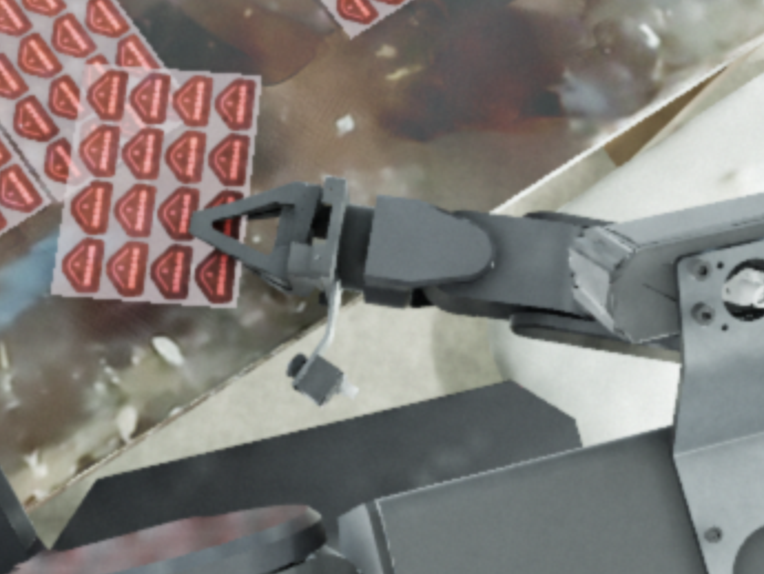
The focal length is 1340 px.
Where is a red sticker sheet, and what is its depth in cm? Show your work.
Pixel: (162, 120)
Edges: (143, 301), (169, 68)
Size in the image = sqrt((169 - 143)**2 + (301 - 68)**2) = 234 px
True size ~ 16.2 cm
Depth = focal length * true size / size in the image = 1340 * 16.2 / 234 = 92.8 cm
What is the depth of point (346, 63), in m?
1.029
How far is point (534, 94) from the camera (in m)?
1.047
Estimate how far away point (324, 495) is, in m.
1.493
